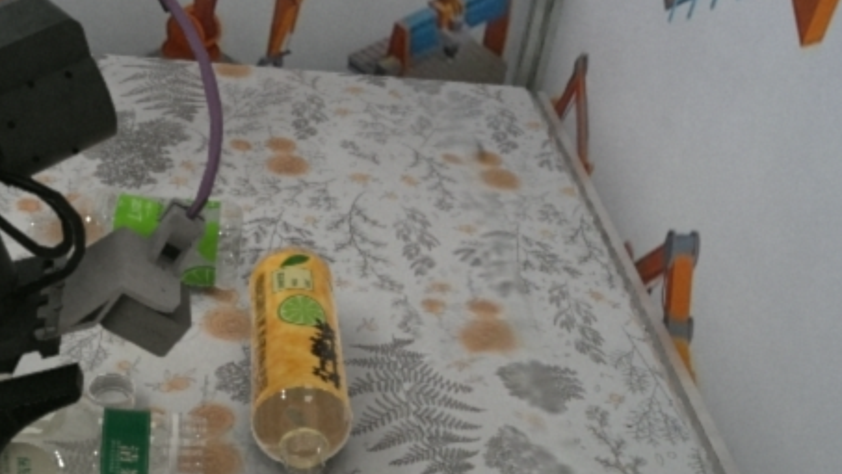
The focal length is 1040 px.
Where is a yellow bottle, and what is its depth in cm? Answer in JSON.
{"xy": [294, 337], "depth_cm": 66.8}
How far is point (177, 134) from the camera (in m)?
1.010
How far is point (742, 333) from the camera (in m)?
0.729
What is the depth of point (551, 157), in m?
1.045
